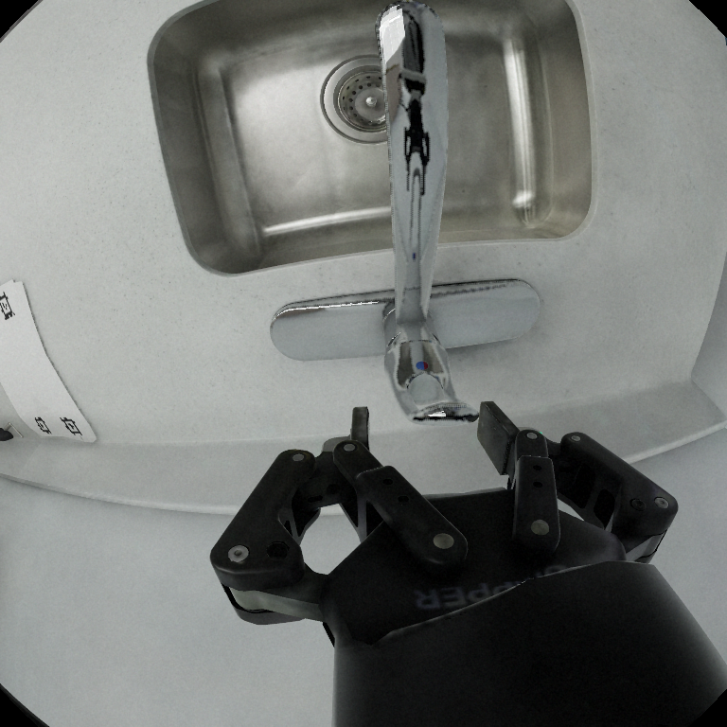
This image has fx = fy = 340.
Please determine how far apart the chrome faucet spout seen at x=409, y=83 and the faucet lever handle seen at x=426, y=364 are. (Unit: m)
0.154 metres
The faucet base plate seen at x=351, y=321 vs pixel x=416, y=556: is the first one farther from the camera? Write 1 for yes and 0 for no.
1
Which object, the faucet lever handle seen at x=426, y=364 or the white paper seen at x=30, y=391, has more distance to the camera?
the white paper
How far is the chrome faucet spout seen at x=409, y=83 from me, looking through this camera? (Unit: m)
0.090 metres
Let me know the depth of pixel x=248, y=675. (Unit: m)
0.174 metres
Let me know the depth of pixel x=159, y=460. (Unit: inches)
14.9 inches
